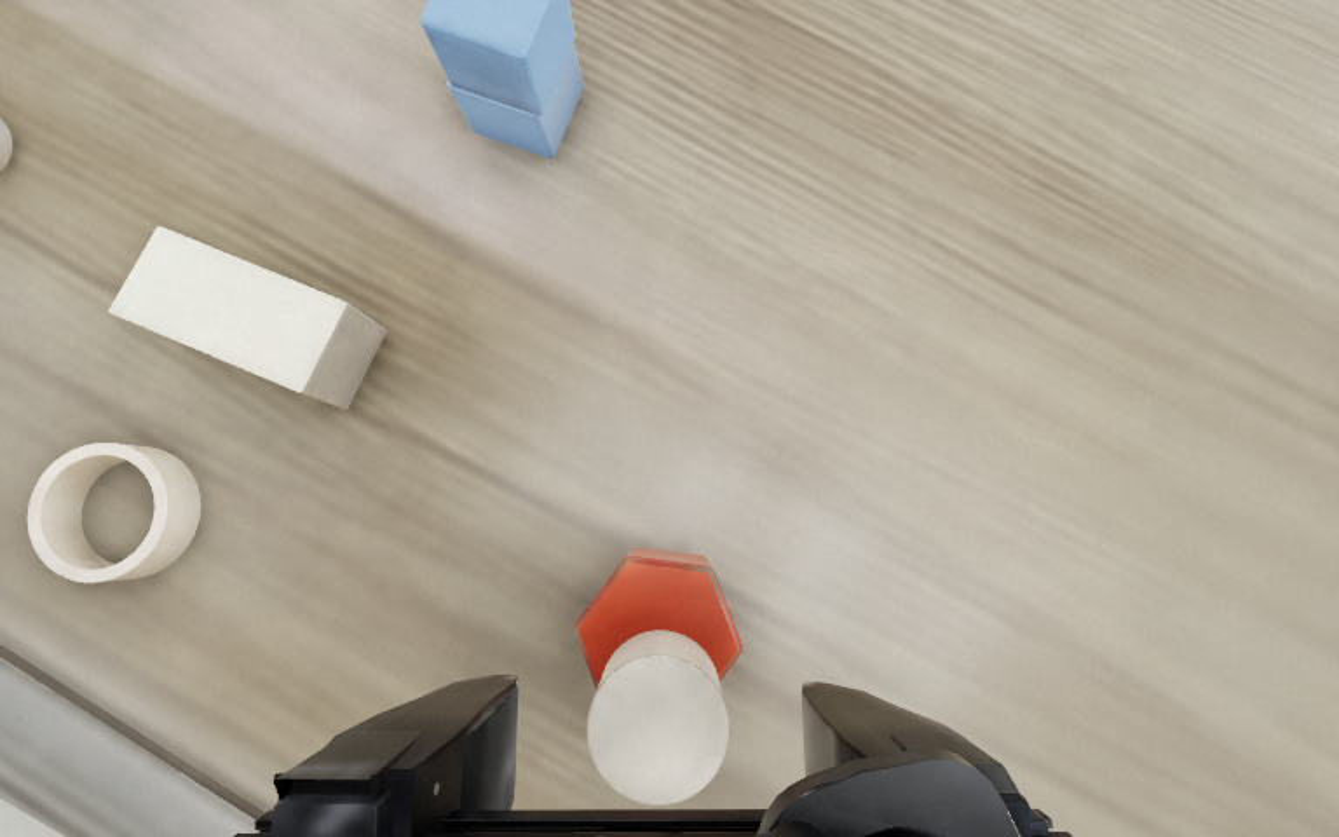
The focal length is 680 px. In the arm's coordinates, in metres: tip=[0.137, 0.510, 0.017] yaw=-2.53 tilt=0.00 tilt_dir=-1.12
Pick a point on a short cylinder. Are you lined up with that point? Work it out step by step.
Short cylinder: pixel (675, 684)
Spot straight below the gripper: (659, 723)
Gap right in the image ≈ 0.003 m
Gap up in the image ≈ 0.008 m
Image right, in the arm's axes = (cos(yaw), sin(yaw)) = (cos(-2.53), sin(-2.53)) = (-0.819, -0.574)
Image up, in the arm's axes = (-sin(yaw), cos(yaw)) = (0.574, -0.819)
Move = gap right · image right + gap up · image up = 0.003 · (-0.819, -0.574) + 0.008 · (0.574, -0.819) = (0.002, -0.008) m
New position = tip + move = (0.137, 0.510) + (0.002, -0.008) = (0.139, 0.502) m
Distance to move = √(0.002² + (-0.008)²) = 0.008 m
Lined up (within 0.02 m)? 0.008 < 0.02, so yes
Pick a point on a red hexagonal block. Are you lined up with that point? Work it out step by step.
Red hexagonal block: pixel (693, 588)
Spot straight below the gripper: (659, 723)
Gap right in the image ≈ 0.007 m
Gap up in the image ≈ 0.023 m
Image right, in the arm's axes = (cos(yaw), sin(yaw)) = (cos(-2.53), sin(-2.53)) = (-0.819, -0.574)
Image up, in the arm's axes = (-sin(yaw), cos(yaw)) = (0.574, -0.819)
Move = gap right · image right + gap up · image up = 0.007 · (-0.819, -0.574) + 0.023 · (0.574, -0.819) = (0.007, -0.023) m
New position = tip + move = (0.137, 0.510) + (0.007, -0.023) = (0.144, 0.487) m
Distance to move = √(0.007² + (-0.023)²) = 0.024 m
Lined up (within 0.02 m)? 0.024 ≥ 0.02, so no
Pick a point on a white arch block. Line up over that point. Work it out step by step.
White arch block: pixel (164, 302)
Spot straight below the gripper: (659, 723)
Gap right in the image ≈ -0.140 m
Gap up in the image ≈ 0.100 m
Image right, in the arm's axes = (cos(yaw), sin(yaw)) = (cos(-2.53), sin(-2.53)) = (-0.819, -0.574)
Image up, in the arm's axes = (-sin(yaw), cos(yaw)) = (0.574, -0.819)
Move = gap right · image right + gap up · image up = -0.140 · (-0.819, -0.574) + 0.100 · (0.574, -0.819) = (0.172, -0.002) m
New position = tip + move = (0.137, 0.510) + (0.172, -0.002) = (0.309, 0.508) m
Distance to move = √(0.172² + (-0.002)²) = 0.172 m
Lined up before moving (within 0.02 m)? 0.172 ≥ 0.02, so no
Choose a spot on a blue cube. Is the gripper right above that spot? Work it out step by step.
Blue cube: pixel (534, 128)
Spot straight below the gripper: (659, 723)
Gap right in the image ≈ -0.040 m
Gap up in the image ≈ 0.159 m
Image right, in the arm's axes = (cos(yaw), sin(yaw)) = (cos(-2.53), sin(-2.53)) = (-0.819, -0.574)
Image up, in the arm's axes = (-sin(yaw), cos(yaw)) = (0.574, -0.819)
Move = gap right · image right + gap up · image up = -0.040 · (-0.819, -0.574) + 0.159 · (0.574, -0.819) = (0.124, -0.107) m
New position = tip + move = (0.137, 0.510) + (0.124, -0.107) = (0.261, 0.403) m
Distance to move = √(0.124² + (-0.107)²) = 0.164 m
Lined up (within 0.02 m)? 0.164 ≥ 0.02, so no
